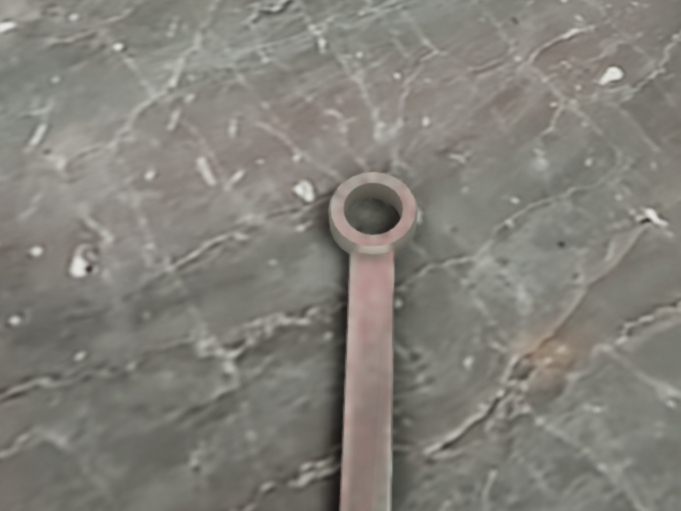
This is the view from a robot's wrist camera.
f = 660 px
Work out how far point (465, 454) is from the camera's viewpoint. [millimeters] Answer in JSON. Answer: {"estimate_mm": 113}
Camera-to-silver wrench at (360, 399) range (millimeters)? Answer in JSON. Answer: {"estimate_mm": 112}
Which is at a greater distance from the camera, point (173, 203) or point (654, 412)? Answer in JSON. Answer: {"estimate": "point (173, 203)"}
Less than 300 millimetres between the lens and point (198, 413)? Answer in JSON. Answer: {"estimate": true}
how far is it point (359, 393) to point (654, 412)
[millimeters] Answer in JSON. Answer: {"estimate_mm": 51}
